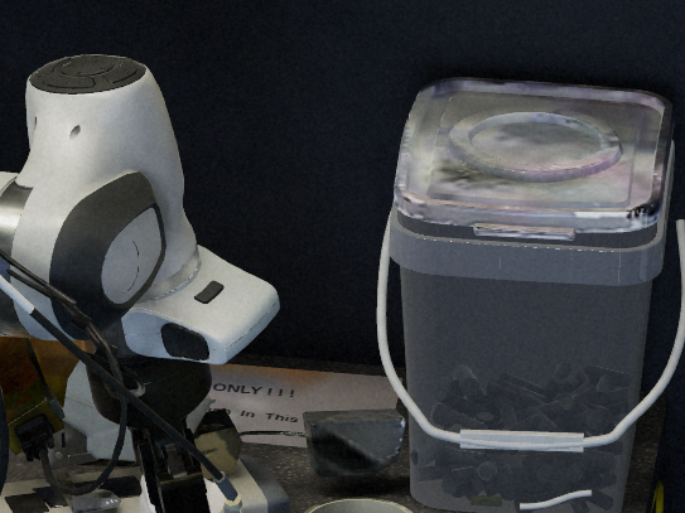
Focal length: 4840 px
true distance the point at <119, 485> to the translucent bucket located at <495, 368> (metres): 0.28
the translucent bucket located at <495, 368> camera depth (metres): 3.38
the point at <235, 456> z-depth (metres): 3.43
the point at <512, 62> depth estimate (metres): 3.55
the point at <119, 485> depth estimate (metres): 3.42
lens-to-point at <139, 434> distance (metres): 2.99
3D distance between the point at <139, 434> and the point at <270, 315> (metres): 0.14
camera range to the point at <592, 11> (metres): 3.53
